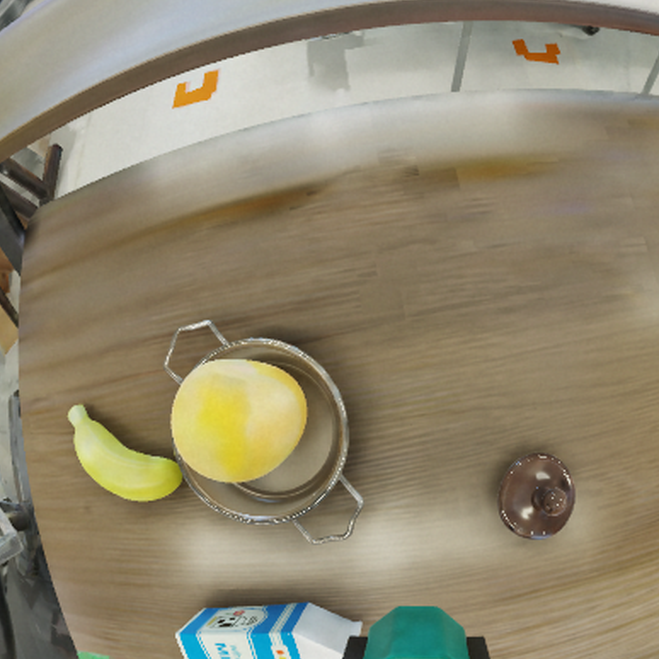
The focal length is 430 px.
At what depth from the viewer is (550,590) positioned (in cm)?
19.8

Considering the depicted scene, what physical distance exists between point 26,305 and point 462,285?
1.118 ft

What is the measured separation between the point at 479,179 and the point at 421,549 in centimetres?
22.9

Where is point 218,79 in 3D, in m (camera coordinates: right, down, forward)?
(-0.378, -0.775, 1.166)

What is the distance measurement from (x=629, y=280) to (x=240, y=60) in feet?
4.409

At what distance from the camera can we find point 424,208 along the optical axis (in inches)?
9.90

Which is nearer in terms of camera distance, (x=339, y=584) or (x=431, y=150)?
(x=339, y=584)

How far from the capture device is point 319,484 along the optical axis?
0.758ft

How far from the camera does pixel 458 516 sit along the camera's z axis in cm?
21.7

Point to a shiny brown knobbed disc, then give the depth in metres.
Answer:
(540,492), 0.192 metres

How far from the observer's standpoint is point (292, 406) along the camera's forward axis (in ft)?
0.659

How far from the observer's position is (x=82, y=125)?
1.258 m

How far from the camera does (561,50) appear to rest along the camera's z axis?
3.251ft

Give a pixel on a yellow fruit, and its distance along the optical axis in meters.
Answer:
[225,438], 0.184 meters

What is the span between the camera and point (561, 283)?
22.8 centimetres

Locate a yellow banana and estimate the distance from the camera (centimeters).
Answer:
(166, 475), 23.5 centimeters

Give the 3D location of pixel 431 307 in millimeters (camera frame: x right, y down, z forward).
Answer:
(58, -13, 240)

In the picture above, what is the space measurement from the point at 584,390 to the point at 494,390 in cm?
5.6

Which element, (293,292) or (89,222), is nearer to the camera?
(293,292)

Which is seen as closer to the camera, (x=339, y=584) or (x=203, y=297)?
(x=339, y=584)
